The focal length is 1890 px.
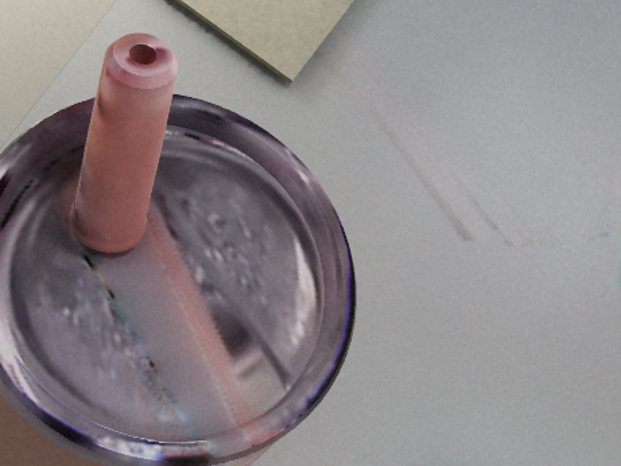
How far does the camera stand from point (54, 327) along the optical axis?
0.429 meters

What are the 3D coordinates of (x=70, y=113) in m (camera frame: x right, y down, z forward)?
(-0.057, -0.028, 0.447)

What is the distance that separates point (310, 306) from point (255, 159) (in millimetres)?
39

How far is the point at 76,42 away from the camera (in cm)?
66.7

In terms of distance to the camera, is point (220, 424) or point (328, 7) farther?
point (328, 7)

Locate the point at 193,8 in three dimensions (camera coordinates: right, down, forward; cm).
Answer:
(-4.2, -8.1, 68.1)

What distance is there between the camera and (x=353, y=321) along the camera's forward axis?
44.8cm

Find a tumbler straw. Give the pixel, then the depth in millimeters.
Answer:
(129, 179), 420 millimeters

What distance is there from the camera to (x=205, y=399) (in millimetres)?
433

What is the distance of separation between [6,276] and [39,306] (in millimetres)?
10

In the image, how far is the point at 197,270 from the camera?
1.460 feet

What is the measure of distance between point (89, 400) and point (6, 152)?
6.1 cm

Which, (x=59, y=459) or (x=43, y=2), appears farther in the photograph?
(x=43, y=2)

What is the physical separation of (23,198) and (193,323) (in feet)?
0.161

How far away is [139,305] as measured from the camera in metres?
0.437

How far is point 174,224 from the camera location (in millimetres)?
448

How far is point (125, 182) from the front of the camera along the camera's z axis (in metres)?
0.420

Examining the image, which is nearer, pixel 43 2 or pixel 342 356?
pixel 342 356
